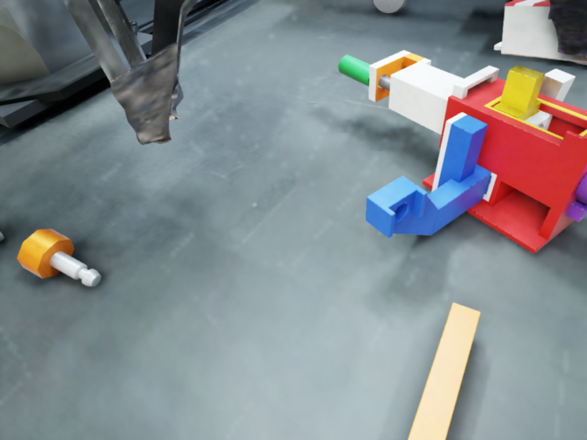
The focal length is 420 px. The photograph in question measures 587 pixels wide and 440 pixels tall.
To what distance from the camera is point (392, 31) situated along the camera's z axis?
0.47 metres

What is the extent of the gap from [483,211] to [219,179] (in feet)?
0.59

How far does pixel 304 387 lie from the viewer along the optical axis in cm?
19.3

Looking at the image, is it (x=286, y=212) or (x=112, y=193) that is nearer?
(x=286, y=212)

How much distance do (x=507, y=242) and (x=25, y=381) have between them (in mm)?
268

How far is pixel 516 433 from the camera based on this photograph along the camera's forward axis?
0.17 metres

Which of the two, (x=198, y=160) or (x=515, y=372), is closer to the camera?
(x=515, y=372)

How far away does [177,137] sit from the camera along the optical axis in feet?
1.16

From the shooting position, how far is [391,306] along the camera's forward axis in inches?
8.63

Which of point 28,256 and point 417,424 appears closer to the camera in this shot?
point 417,424

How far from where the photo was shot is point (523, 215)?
250 mm

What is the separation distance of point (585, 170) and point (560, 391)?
0.10 meters

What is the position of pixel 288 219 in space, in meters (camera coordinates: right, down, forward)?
(-0.004, -0.001, 0.272)

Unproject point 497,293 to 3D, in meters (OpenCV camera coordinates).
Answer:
(0.107, 0.038, 0.219)

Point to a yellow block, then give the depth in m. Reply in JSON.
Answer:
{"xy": [527, 81], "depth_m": 0.216}

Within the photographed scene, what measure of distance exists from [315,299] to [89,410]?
121mm

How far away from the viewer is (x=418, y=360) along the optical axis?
0.647 ft

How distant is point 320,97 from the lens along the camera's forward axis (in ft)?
1.24
